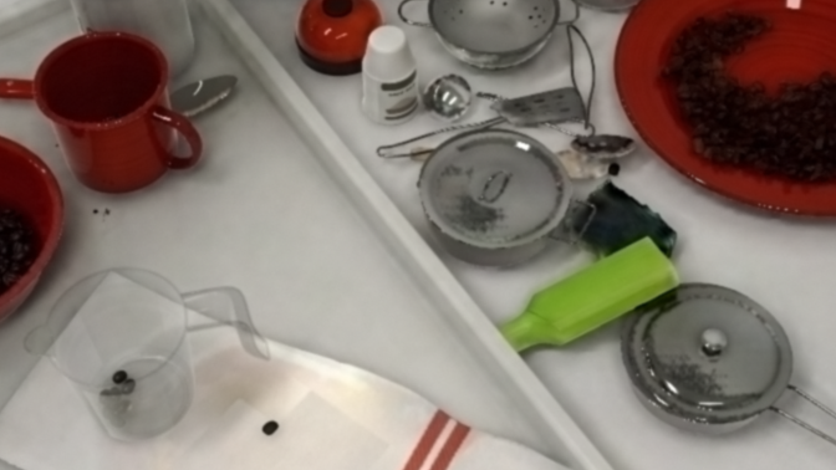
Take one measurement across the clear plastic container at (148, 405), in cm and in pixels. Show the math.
Real size ≈ 10.3 cm
Opposite edges: (73, 390), (223, 286)
Size in the image = sqrt((223 - 73)^2 + (390 - 286)^2) = 183 px
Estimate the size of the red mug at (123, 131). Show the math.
Real size ≈ 11.3 cm
Opposite edges: (81, 36), (148, 186)
Size in the image = sqrt((148 - 81)^2 + (186 - 36)^2) = 164 px
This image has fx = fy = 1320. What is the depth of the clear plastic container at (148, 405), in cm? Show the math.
Distance from the camera = focal length * real size / size in the image = 1320 * 10.3 / 183 = 74.3 cm
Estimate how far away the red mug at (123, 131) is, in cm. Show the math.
Distance from the camera = focal length * real size / size in the image = 1320 * 11.3 / 164 = 91.0 cm
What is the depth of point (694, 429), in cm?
78.8
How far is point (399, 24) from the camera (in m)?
1.024
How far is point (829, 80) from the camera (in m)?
0.946
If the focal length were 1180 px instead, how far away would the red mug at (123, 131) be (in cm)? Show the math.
Distance from the camera = focal length * real size / size in the image = 1180 * 11.3 / 164 = 81.3 cm
